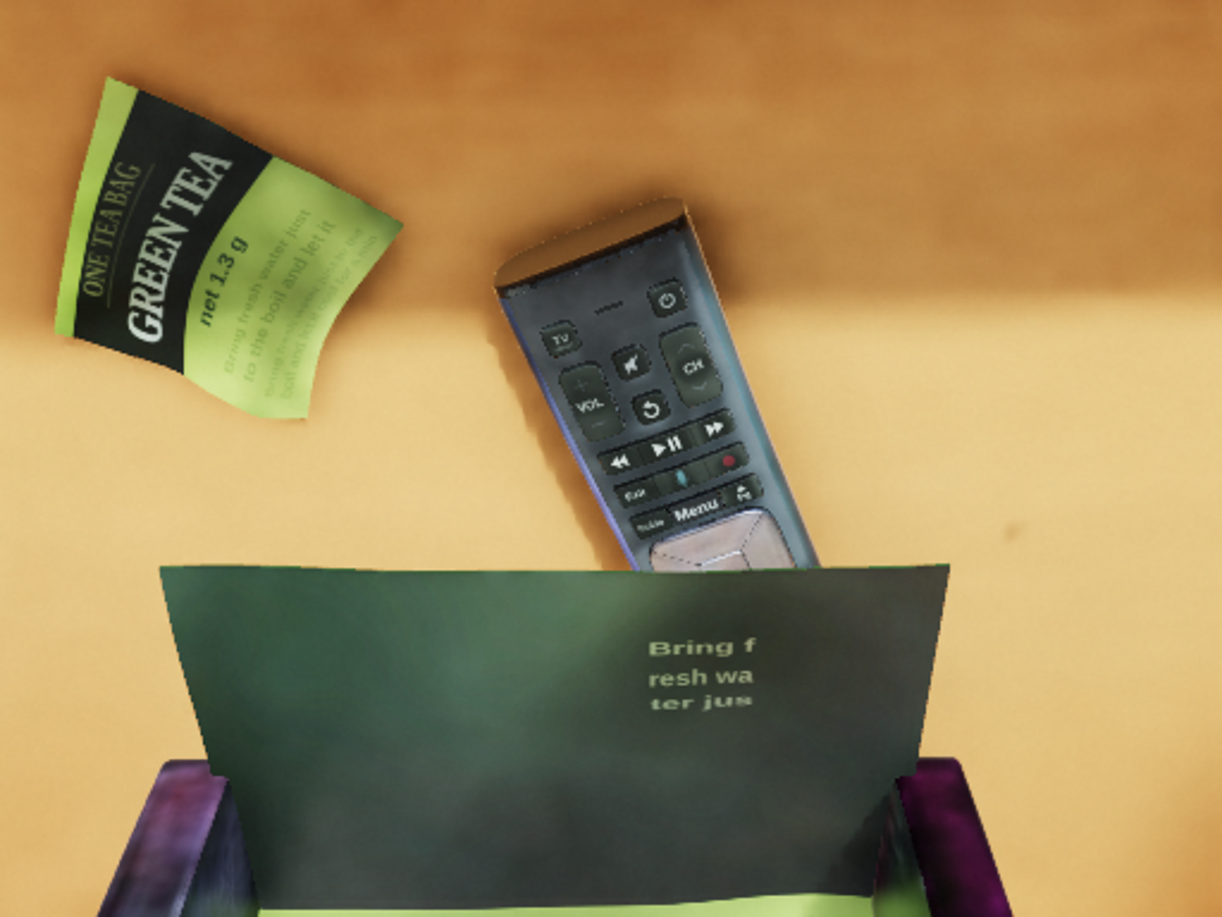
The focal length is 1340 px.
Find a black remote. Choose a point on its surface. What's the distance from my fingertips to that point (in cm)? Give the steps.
Where the fingertips would meet: pixel (565, 799), depth: about 14.4 cm
Black remote: pixel (688, 419), depth: about 33.3 cm
Forward = object depth - fingertip depth = 33.3 - 14.4 = 18.9 cm
Right of the fingertips: about 2.4 cm
Down from the fingertips: about -4.6 cm
Distance = sqrt(forward^2 + right^2 + down^2) = sqrt(18.9^2 + 2.4^2 + (-4.6)^2) = 19.6 cm
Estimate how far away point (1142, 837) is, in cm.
44.6
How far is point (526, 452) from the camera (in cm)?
36.6
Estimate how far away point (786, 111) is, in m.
0.324
